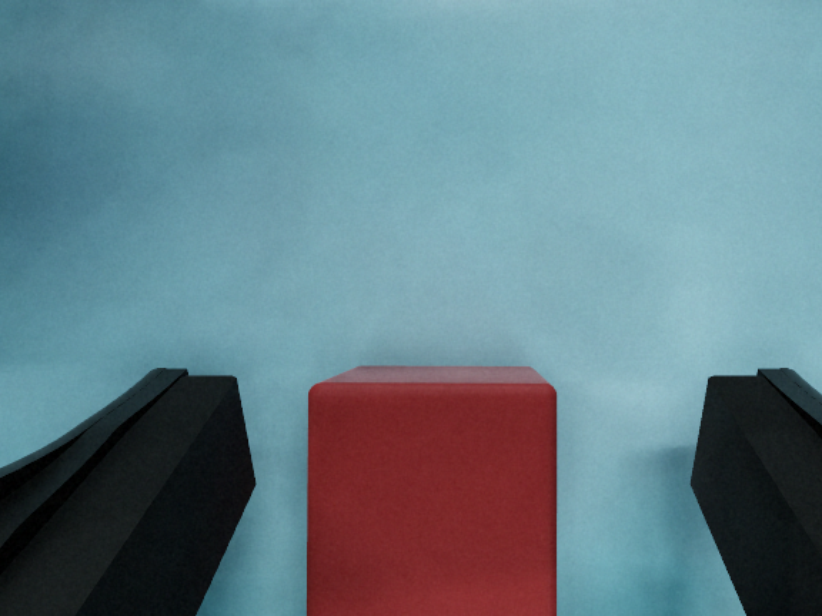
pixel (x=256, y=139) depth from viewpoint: 12.1 cm
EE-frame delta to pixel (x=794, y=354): 6.0 cm to the right, 0.0 cm up, 1.6 cm forward
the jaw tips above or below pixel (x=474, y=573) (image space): above
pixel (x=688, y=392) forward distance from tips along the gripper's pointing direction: 1.2 cm
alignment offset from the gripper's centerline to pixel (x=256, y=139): 4.1 cm to the left, 3.7 cm up
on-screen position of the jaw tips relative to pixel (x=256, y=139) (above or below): below
